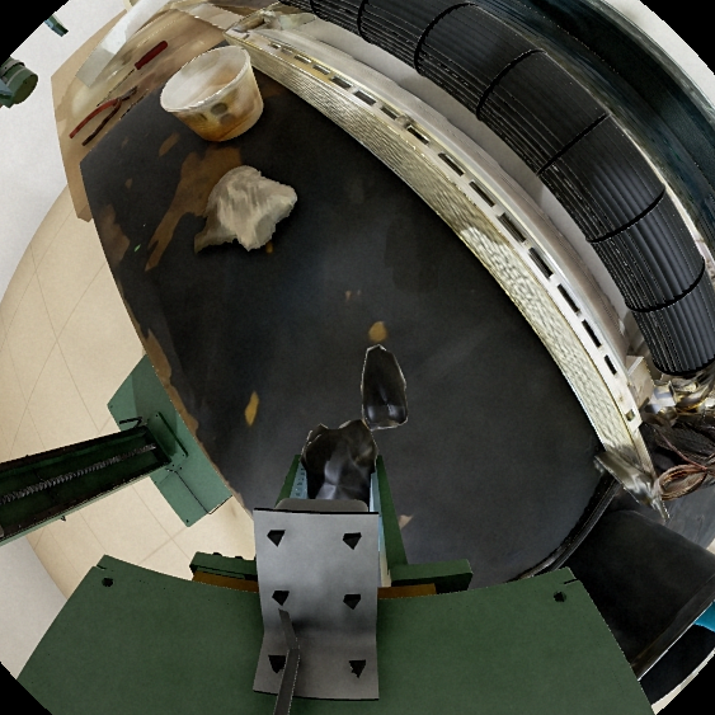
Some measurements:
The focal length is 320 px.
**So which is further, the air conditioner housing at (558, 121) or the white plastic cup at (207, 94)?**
The white plastic cup

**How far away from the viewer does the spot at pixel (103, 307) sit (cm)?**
About 113.2 cm

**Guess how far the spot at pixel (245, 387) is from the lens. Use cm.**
About 29.2 cm

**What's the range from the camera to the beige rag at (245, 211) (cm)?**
About 27.1 cm

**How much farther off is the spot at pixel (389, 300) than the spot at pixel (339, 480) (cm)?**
About 14.0 cm

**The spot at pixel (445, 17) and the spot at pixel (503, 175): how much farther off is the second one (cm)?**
About 11.5 cm

